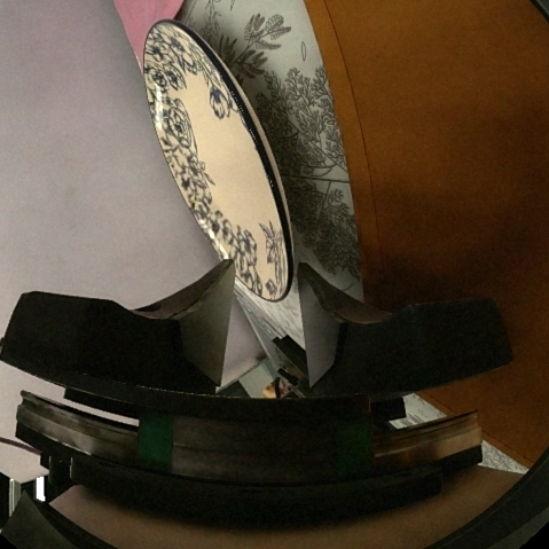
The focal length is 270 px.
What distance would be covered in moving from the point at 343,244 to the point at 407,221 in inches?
1.88

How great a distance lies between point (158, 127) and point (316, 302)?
0.783 ft

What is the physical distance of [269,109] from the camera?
0.364ft

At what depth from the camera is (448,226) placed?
0.220ft

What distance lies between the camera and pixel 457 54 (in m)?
0.04

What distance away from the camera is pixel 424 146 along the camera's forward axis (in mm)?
59

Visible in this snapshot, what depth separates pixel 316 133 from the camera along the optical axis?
97mm

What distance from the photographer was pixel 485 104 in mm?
38

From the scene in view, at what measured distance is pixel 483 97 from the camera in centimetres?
3.8

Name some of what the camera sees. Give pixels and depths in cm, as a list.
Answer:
- cream plate (210, 146): 18.0 cm

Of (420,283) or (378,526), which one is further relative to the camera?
(420,283)

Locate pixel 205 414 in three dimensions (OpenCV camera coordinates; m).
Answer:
(-0.008, 0.016, 0.028)

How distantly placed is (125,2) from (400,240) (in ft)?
1.25

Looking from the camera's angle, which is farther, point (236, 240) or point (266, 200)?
point (236, 240)

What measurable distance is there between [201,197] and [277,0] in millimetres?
217

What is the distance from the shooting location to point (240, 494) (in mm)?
25

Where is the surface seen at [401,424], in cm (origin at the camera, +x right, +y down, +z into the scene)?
(10.0, 12.2, 18.0)

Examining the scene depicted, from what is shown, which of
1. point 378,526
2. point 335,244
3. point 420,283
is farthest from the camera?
point 335,244
